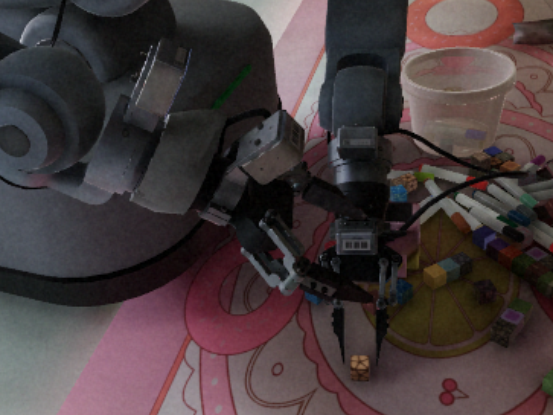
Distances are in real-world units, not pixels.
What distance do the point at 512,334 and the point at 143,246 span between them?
429 millimetres

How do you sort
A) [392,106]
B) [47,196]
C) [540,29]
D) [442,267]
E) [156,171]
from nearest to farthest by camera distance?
[156,171]
[47,196]
[392,106]
[442,267]
[540,29]

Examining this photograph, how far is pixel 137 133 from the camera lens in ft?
1.585

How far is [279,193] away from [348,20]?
345 mm

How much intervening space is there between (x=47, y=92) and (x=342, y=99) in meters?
0.402

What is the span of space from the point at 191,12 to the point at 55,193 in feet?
1.405

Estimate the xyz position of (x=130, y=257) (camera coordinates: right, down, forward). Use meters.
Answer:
(-0.179, 0.059, 0.790)

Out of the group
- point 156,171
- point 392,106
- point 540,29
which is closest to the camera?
point 156,171

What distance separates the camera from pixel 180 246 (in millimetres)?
829

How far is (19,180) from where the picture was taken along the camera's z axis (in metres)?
0.505

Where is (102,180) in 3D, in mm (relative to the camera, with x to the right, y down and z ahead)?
(-133, -21, 492)

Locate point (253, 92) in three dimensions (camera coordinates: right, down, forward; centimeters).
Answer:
(-3.7, -17.1, 98.1)

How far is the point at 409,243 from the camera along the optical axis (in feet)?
2.807

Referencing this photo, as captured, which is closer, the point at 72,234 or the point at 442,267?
the point at 72,234

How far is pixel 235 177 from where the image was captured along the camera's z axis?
50.2 cm

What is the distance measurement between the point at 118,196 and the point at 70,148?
26.6 centimetres

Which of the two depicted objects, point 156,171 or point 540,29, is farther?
point 540,29

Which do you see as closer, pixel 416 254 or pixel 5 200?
pixel 5 200

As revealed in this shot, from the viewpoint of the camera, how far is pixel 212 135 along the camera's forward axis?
20.16 inches

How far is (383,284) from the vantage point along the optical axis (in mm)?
744

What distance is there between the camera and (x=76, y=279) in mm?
792

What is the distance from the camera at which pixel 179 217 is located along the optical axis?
0.817 m

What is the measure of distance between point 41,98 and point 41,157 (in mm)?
43
